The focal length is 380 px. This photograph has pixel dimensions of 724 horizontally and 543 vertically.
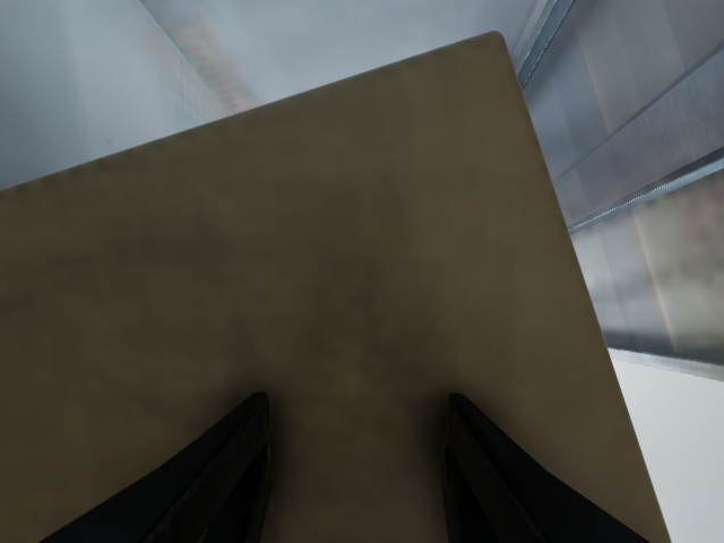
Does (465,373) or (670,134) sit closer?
(465,373)

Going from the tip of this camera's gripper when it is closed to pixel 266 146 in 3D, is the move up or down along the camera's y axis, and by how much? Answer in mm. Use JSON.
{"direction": "up", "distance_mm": 69}

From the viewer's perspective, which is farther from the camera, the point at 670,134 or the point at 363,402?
the point at 670,134

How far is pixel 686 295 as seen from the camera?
1.066 feet

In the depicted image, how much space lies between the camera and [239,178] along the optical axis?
0.099 meters

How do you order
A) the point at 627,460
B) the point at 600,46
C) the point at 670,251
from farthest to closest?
the point at 600,46 → the point at 670,251 → the point at 627,460

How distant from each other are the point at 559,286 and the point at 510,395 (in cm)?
3.0

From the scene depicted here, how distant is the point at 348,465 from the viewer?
0.097m

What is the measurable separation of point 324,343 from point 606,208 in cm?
36.5

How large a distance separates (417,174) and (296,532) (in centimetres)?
9.6

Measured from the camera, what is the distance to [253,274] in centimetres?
9.9

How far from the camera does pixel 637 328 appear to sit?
40.0 centimetres

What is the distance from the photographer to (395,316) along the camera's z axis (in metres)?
0.097

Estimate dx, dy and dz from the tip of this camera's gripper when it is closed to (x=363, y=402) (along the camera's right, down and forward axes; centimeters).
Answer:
(0.2, -0.3, 0.1)

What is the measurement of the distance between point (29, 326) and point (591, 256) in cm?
51.5

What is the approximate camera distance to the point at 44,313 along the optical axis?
3.98 inches

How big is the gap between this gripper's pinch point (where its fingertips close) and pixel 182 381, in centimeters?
4.5

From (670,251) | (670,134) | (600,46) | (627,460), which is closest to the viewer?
(627,460)

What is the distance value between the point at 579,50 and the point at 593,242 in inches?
8.36

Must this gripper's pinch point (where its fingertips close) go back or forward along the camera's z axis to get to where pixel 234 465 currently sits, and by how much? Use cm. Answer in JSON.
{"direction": "back", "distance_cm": 2.5}

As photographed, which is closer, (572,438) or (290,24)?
(572,438)

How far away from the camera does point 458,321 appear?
96 mm

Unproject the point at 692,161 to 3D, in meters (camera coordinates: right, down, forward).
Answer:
(0.226, -0.075, 0.253)

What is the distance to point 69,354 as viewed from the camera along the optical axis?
0.330ft

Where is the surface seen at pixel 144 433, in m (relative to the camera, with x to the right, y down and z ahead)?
(-0.056, 0.042, 0.099)

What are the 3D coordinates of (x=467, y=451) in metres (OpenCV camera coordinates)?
(0.021, 0.035, 0.073)

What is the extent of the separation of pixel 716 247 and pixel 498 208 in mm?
304
